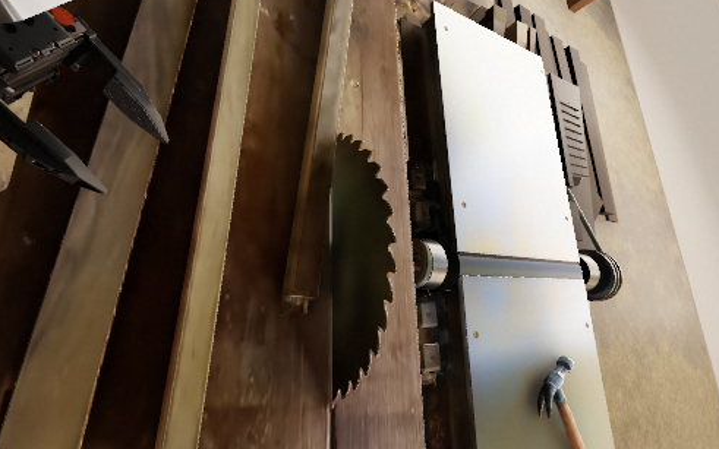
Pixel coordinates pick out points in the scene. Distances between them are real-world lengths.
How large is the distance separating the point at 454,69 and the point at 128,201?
694 millimetres

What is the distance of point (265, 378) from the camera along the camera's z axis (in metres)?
0.434

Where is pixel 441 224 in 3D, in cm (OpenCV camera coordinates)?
(16.4, -0.2, 72.2)

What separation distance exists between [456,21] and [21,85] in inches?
33.47

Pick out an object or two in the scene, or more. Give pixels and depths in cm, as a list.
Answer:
- brown wooden bar [308,212]: 46.0 cm

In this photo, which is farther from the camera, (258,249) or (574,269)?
(574,269)

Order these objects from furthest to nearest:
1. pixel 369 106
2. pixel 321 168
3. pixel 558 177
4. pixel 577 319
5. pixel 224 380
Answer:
pixel 558 177
pixel 577 319
pixel 369 106
pixel 321 168
pixel 224 380

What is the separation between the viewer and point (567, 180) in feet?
3.053

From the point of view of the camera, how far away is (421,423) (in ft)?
1.755

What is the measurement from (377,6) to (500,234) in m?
0.514

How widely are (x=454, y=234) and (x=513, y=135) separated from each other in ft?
1.110

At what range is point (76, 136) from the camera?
0.375m

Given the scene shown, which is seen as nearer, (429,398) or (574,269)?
(429,398)

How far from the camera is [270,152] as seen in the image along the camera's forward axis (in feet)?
1.611

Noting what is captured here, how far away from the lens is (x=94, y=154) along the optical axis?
1.161 feet

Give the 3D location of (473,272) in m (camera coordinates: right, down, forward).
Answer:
(0.214, 0.089, 0.683)

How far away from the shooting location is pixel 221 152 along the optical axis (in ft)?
1.302

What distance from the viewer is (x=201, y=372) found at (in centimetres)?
34.8
